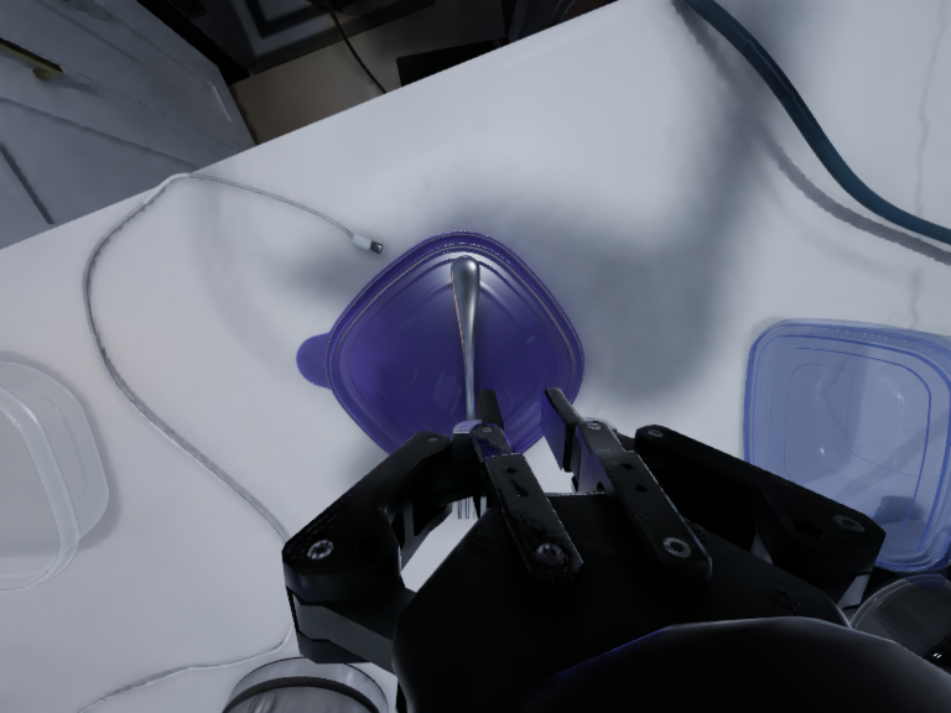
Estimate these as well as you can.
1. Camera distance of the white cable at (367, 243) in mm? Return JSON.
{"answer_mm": 237}
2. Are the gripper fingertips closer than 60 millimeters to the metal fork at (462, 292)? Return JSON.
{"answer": false}
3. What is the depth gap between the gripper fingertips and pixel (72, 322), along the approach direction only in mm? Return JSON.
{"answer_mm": 102}
